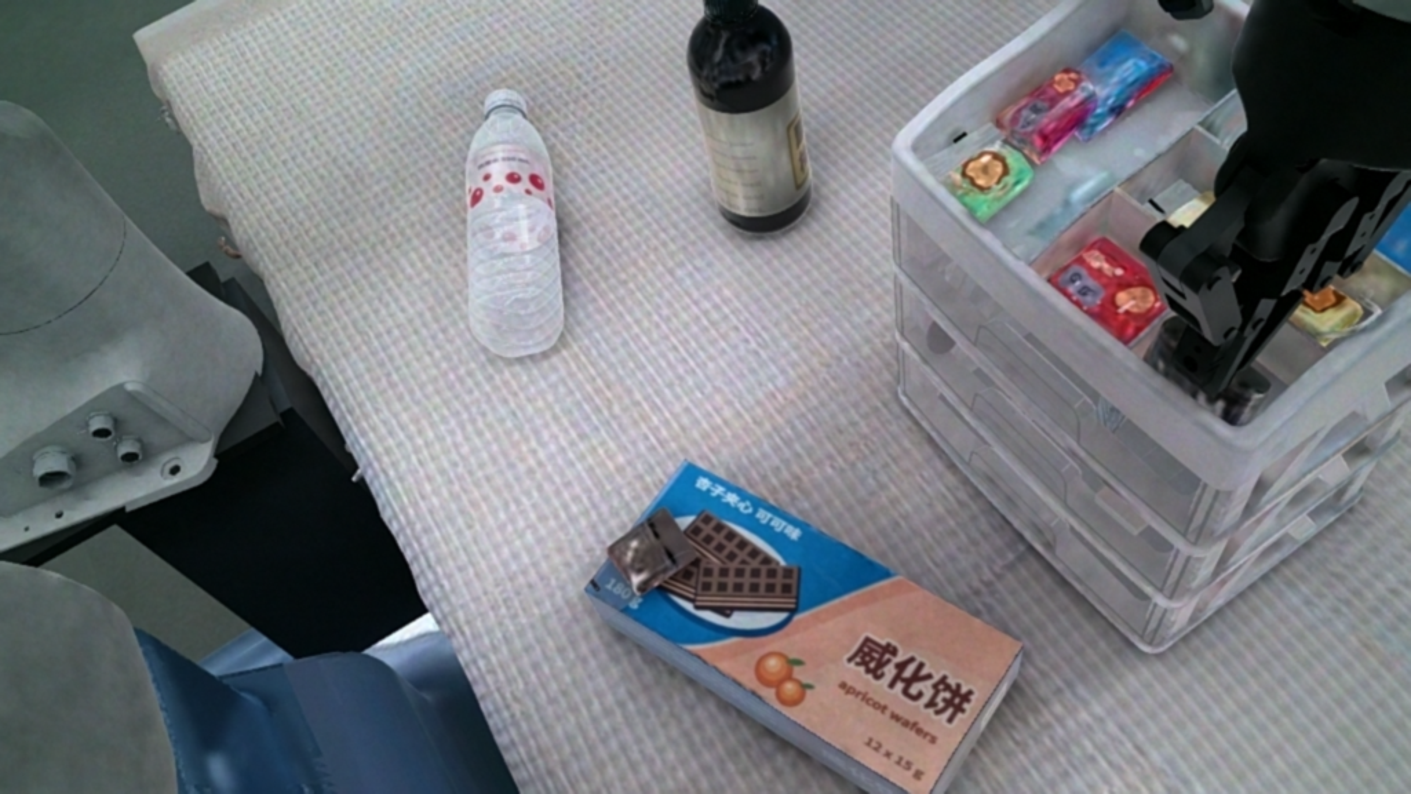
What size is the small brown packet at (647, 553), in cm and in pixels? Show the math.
True span ≈ 6.1 cm
Opposite edges: (589, 595), (681, 530)
Span in pixels = sqrt((681 - 589)^2 + (595 - 530)^2) = 113 px
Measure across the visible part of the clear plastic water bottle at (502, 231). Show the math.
True span ≈ 5.9 cm
Opposite edges: (467, 233), (556, 230)
Span in pixels = sqrt((556 - 467)^2 + (233 - 230)^2) = 89 px
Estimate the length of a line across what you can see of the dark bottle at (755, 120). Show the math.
True span ≈ 6.4 cm
Opposite edges: (701, 131), (801, 111)
Span in pixels = sqrt((801 - 701)^2 + (131 - 111)^2) = 102 px
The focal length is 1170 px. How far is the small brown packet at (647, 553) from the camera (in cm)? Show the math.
Distance from the camera = focal length * true span / span in pixels = 1170 * 6.1 / 113 = 63.2 cm
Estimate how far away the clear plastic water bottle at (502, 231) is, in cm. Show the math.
Distance from the camera = focal length * true span / span in pixels = 1170 * 5.9 / 89 = 77.6 cm
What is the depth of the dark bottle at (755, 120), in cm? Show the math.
Distance from the camera = focal length * true span / span in pixels = 1170 * 6.4 / 102 = 73.4 cm
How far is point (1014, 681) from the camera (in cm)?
61.6
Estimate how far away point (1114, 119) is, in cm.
55.3
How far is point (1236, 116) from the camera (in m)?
0.518
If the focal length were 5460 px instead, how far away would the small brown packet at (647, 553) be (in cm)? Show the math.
Distance from the camera = focal length * true span / span in pixels = 5460 * 6.1 / 113 = 294.7 cm
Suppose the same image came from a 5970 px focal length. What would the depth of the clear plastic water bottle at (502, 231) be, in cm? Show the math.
Distance from the camera = focal length * true span / span in pixels = 5970 * 5.9 / 89 = 395.8 cm
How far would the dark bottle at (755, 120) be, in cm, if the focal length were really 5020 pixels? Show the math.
Distance from the camera = focal length * true span / span in pixels = 5020 * 6.4 / 102 = 315.0 cm
